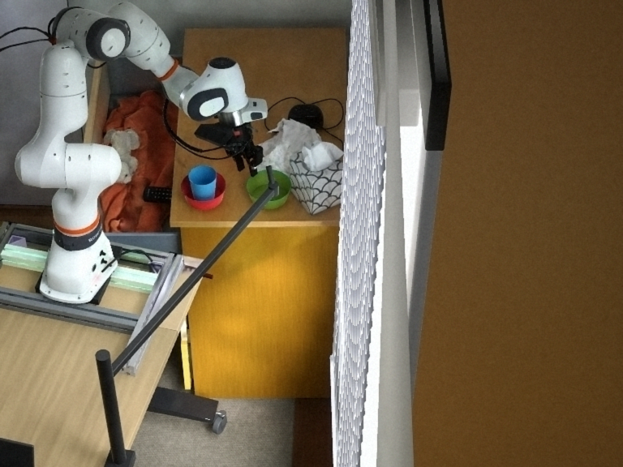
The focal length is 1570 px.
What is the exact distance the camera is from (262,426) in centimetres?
463.1

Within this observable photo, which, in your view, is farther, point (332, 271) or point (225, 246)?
point (332, 271)

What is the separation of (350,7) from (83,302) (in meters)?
1.369

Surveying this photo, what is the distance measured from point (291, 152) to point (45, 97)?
826 mm

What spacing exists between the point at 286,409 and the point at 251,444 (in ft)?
0.538

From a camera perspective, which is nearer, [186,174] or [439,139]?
[439,139]

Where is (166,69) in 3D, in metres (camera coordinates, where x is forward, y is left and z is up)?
(4.020, 0.372, 0.422)

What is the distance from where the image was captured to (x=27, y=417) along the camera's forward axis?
12.375 feet

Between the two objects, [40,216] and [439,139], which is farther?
[40,216]

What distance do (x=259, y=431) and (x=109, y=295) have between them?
2.635 feet

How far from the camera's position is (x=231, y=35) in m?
4.706

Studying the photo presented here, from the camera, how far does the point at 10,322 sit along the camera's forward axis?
3.981m

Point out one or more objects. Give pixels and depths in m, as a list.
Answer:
- black remote control (162,192): 4.520 m
- patterned tissue box (316,195): 4.148 m
- blue cup (206,187): 4.163 m

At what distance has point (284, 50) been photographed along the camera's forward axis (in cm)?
465.7

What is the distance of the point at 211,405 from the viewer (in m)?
4.552

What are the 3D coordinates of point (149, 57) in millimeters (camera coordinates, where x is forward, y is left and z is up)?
(3835, 396, 430)

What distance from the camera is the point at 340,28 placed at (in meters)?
4.725

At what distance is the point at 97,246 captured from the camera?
397.1 centimetres
